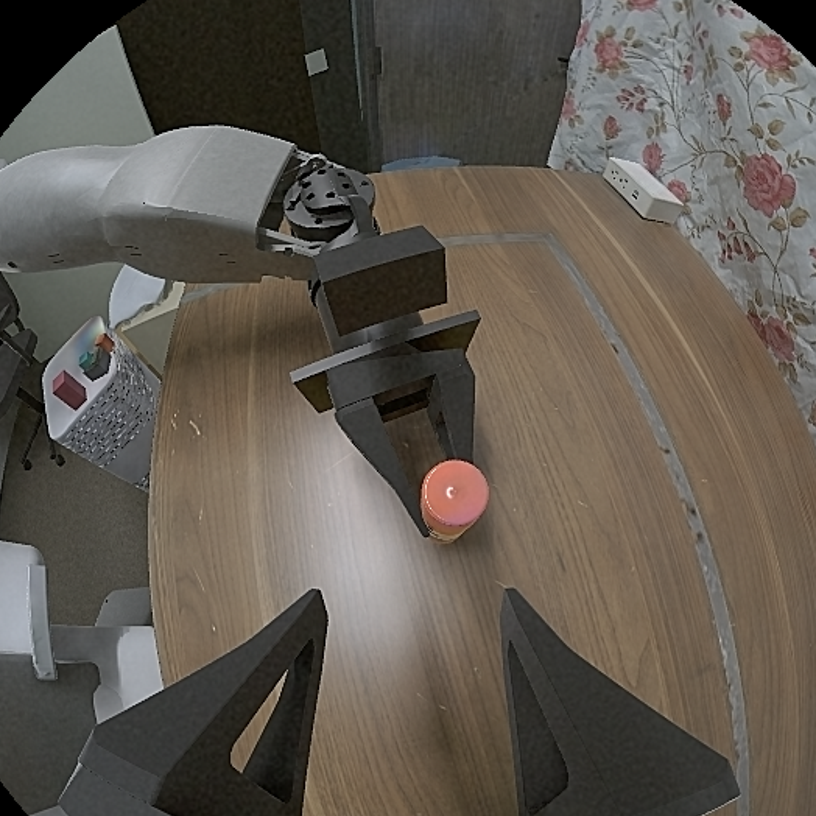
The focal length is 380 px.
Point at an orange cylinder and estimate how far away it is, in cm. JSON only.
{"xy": [464, 485], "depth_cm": 14.7}
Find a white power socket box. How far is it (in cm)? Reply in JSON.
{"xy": [629, 184], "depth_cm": 43.2}
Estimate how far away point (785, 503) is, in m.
0.278
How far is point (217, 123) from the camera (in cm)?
90.6
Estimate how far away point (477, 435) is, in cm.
29.3
